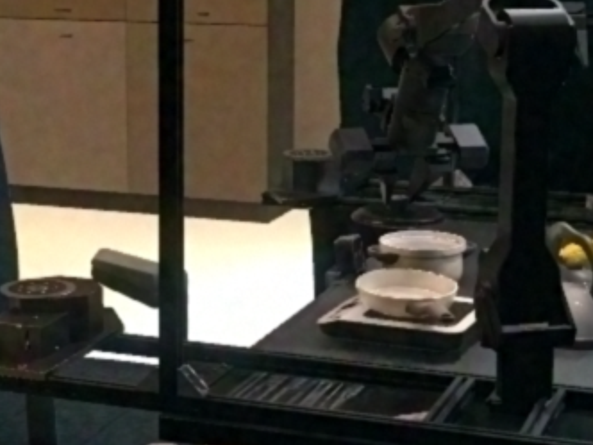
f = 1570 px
Question: From this vantage point, how far off is the pan @ x=420, y=290 (centimeters)?
Answer: 189

Question: Camera distance of the spot at x=576, y=408 (centimeters)?
Answer: 163

Question: Please report the distance between the lens and the spot at x=468, y=370. Give it in centimeters.
Answer: 174

